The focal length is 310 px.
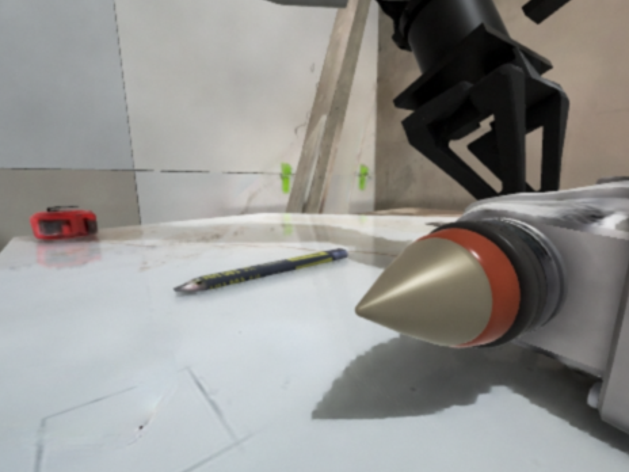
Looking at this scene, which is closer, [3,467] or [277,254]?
[3,467]

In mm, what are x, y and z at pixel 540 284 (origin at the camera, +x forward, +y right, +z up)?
(86, 60, -13)

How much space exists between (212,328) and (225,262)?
12.9 cm

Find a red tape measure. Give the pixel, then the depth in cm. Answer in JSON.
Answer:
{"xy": [77, 219], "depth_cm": 39.5}

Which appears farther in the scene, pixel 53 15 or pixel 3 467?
pixel 53 15

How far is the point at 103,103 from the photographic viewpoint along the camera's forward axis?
0.700 metres

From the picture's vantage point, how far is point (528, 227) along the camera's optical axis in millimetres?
100

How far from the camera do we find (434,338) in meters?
0.083

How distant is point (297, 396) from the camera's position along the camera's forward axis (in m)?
0.107

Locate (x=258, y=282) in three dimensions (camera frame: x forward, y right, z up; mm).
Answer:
(224, -41, -34)

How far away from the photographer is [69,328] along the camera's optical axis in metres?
0.157

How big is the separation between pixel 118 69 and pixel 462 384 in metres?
0.892

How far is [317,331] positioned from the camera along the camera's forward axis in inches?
6.00

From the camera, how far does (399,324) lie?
78 mm

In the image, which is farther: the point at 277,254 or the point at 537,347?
the point at 277,254

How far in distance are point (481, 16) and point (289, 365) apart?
0.782 ft

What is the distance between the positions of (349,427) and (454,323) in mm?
46

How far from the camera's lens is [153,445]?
8.7 centimetres
